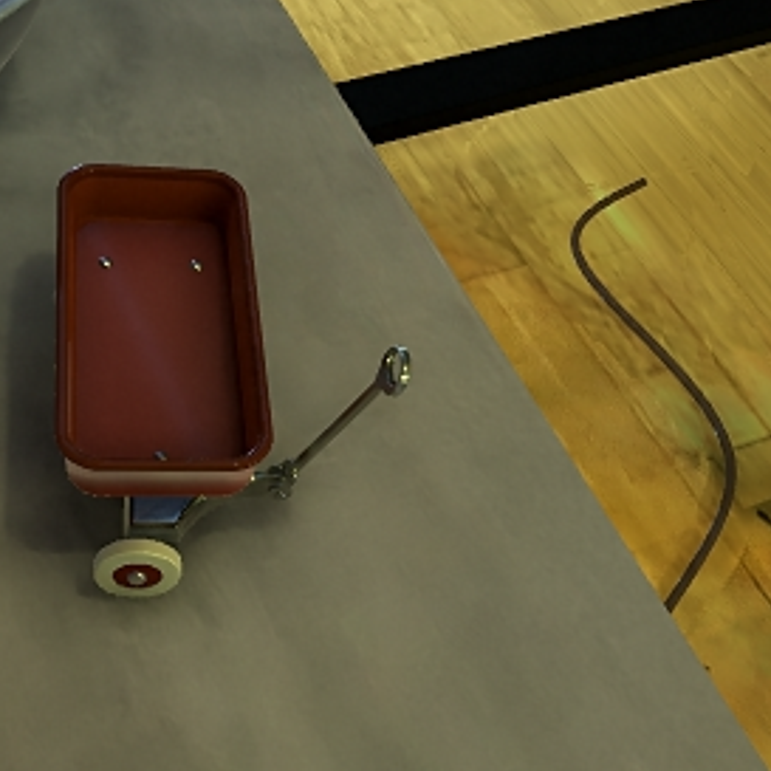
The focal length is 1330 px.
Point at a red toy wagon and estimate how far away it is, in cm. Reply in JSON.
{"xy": [139, 295], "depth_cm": 35.5}
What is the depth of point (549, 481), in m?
0.38
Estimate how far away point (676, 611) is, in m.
1.28
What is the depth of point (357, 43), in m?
1.73
